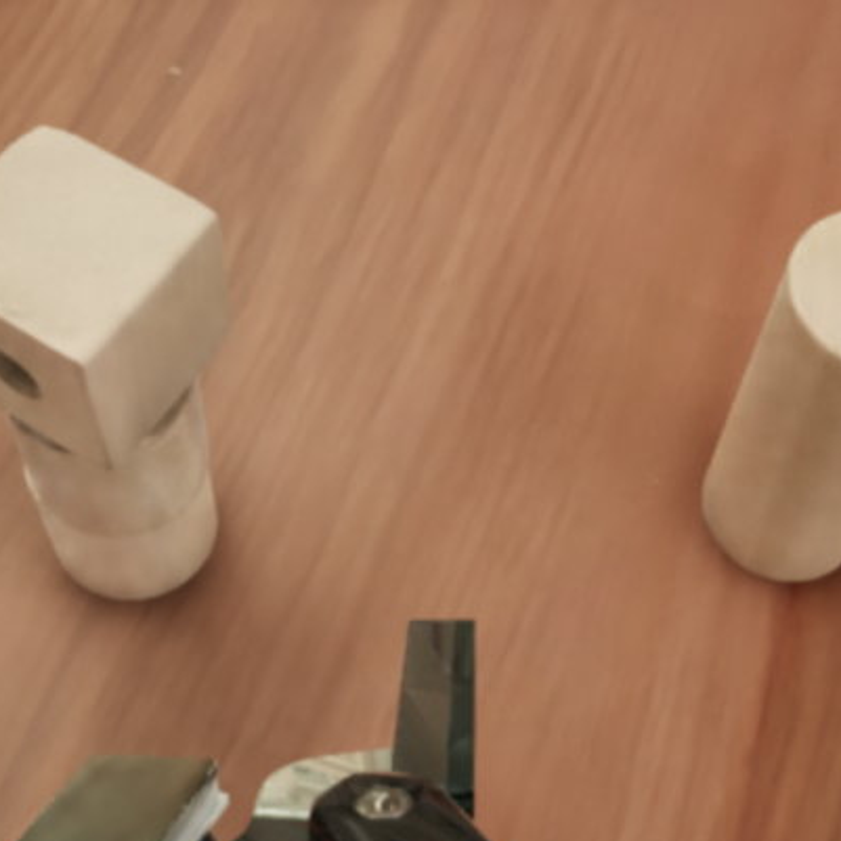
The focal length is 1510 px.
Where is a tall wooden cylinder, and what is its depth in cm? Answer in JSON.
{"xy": [833, 347], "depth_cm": 23.4}
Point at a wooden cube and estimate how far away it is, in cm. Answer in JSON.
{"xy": [141, 292], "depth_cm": 19.0}
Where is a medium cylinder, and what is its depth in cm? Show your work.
Position in the image: (181, 458)
Edges: (31, 481), (207, 449)
Apparent size = √((207 − 31)² + (481 − 449)²) = 179 px
Real size ≈ 2.7 cm
Distance from the camera = focal length × real size / apparent size = 1510 × 2.7 / 179 = 22.8 cm
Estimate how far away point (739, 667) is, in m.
0.276
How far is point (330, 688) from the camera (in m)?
0.265
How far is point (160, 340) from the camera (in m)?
0.201
